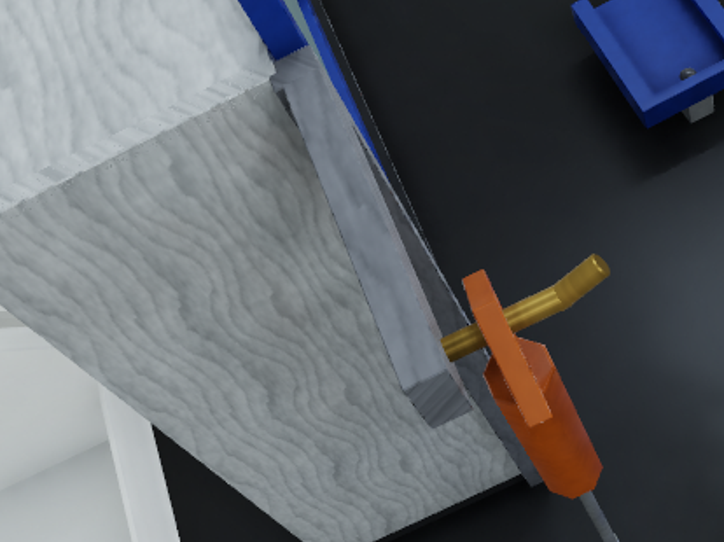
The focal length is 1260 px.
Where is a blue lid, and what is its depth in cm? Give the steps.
Location: (677, 67)
Endpoints: (612, 78), (720, 5)
Apparent span = √((720 - 612)² + (78 - 5)²) = 130 px
Physical span ≈ 5.5 cm
Distance from the camera = focal length × physical span / apparent span = 1260 × 5.5 / 130 = 53.3 cm
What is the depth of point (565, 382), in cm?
50.8
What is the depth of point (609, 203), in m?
0.54
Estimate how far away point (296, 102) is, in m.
0.26
